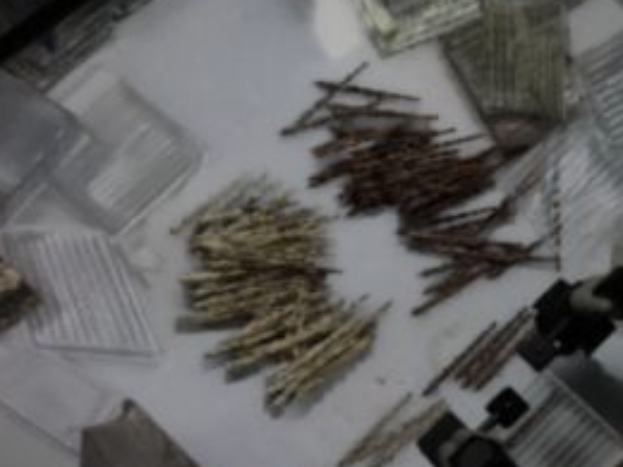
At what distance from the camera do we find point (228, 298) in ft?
10.813

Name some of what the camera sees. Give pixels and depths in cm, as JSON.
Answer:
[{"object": "empty clear tray", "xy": [65, 317], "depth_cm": 328.5}]

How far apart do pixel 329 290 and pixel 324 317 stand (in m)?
0.042

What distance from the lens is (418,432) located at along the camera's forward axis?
10.765ft

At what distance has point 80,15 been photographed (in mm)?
3299

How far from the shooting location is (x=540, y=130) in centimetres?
344.1

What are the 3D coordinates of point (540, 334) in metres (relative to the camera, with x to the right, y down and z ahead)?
(0.303, 0.134, 3.168)

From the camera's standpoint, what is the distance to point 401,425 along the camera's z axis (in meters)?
3.285

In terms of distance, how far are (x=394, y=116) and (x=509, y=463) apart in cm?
67.8

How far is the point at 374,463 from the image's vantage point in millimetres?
3255

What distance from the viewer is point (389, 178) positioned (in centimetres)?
339.1

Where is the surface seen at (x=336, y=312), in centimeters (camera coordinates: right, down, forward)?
(3.5, 11.1, 331.3)

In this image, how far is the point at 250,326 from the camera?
10.792 feet
